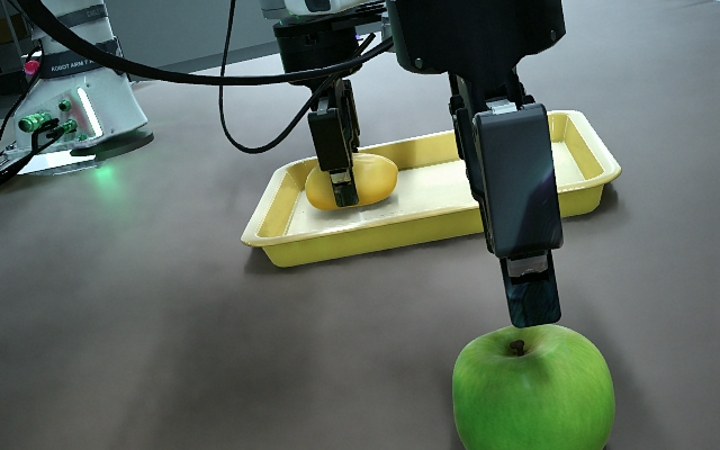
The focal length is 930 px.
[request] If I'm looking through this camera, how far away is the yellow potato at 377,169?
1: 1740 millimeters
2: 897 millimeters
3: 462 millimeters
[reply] 2
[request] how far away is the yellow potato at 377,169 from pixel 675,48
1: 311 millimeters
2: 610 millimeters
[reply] 2
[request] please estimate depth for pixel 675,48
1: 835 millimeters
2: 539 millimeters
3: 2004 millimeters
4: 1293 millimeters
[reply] 4
